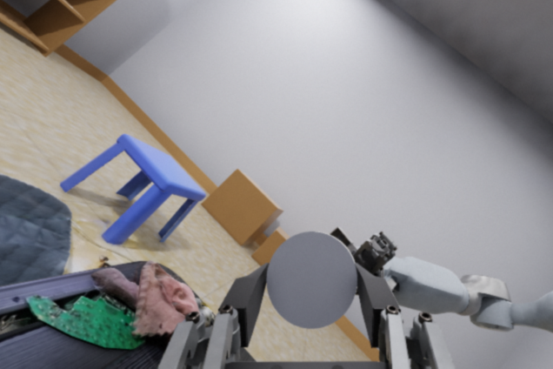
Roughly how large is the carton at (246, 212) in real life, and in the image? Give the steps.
Real span ≈ 49.3 cm
Opposite edges: (220, 186), (264, 230)
Span in pixels = sqrt((264 - 220)^2 + (230 - 186)^2) = 62 px
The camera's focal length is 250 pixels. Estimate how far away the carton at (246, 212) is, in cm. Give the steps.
Depth = focal length * real span / span in pixels = 250 * 49.3 / 62 = 198.8 cm
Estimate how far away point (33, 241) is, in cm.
55.7
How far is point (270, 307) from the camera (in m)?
1.387
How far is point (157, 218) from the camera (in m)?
1.193
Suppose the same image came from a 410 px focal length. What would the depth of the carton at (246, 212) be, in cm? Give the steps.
Depth = focal length * real span / span in pixels = 410 * 49.3 / 62 = 326.0 cm
